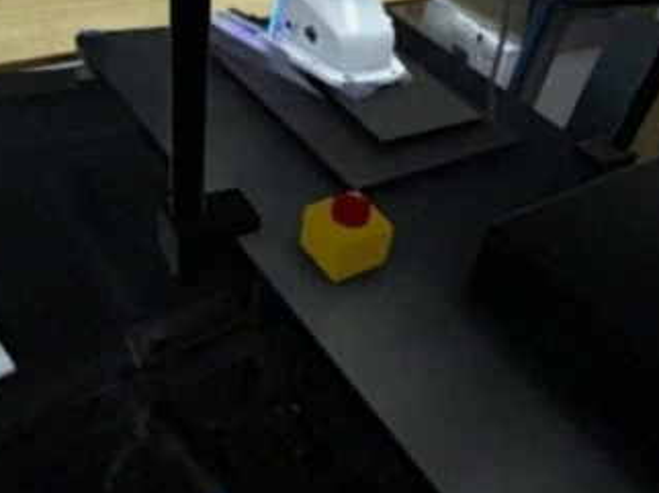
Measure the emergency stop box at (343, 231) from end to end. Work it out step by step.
Physical size ≈ 8.8 cm
Endpoints: (318, 202), (373, 265)
Size in the image = √((373 - 318)² + (265 - 202)²) = 84 px
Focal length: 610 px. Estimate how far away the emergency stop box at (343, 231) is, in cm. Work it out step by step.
Distance from the camera = focal length · physical size / size in the image = 610 · 8.8 / 84 = 63.9 cm
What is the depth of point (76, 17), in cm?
104.4
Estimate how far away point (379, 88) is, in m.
0.88
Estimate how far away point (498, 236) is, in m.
0.60
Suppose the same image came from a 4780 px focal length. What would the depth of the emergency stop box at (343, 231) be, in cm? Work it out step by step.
Distance from the camera = focal length · physical size / size in the image = 4780 · 8.8 / 84 = 500.8 cm
